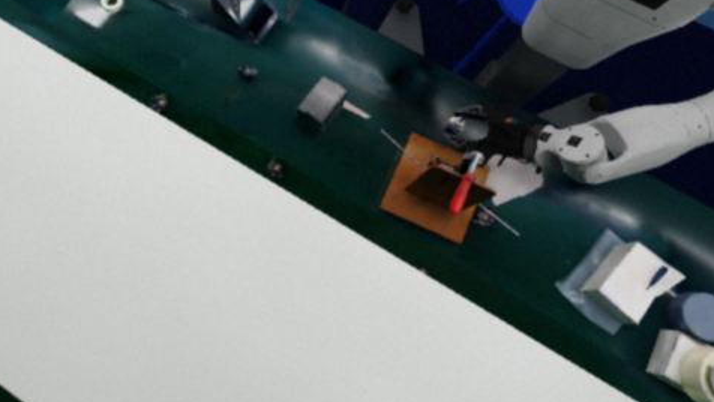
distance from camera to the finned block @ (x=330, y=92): 1.20 m
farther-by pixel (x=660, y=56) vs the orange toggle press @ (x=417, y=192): 1.02 m
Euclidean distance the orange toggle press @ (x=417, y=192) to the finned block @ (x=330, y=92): 0.28 m
